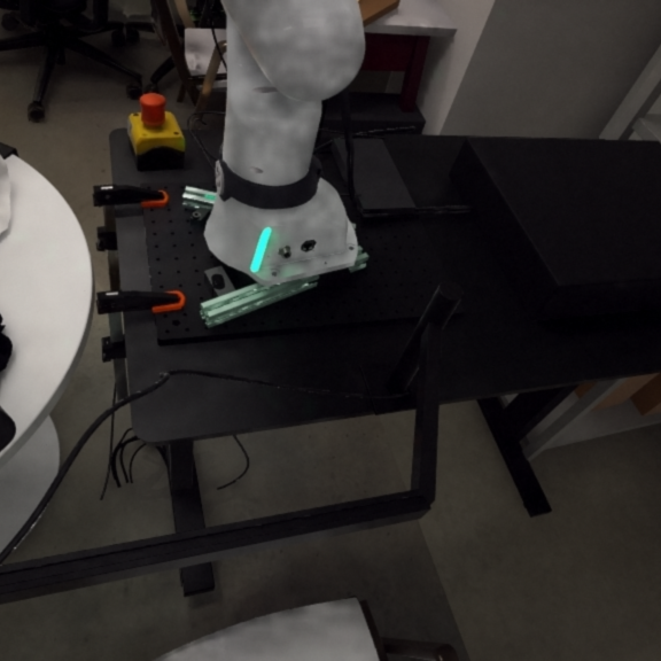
<question>Need the emergency stop button at <160, 133>'s length. Use m.</question>
<answer>~0.12 m</answer>
<question>I need to know which of the emergency stop button at <160, 133> and the desk chair at <52, 33> is farther from the camera.</question>
<answer>The desk chair</answer>
<question>Do you know how wide the emergency stop button at <160, 133> is? Use m.</question>
<answer>~0.08 m</answer>
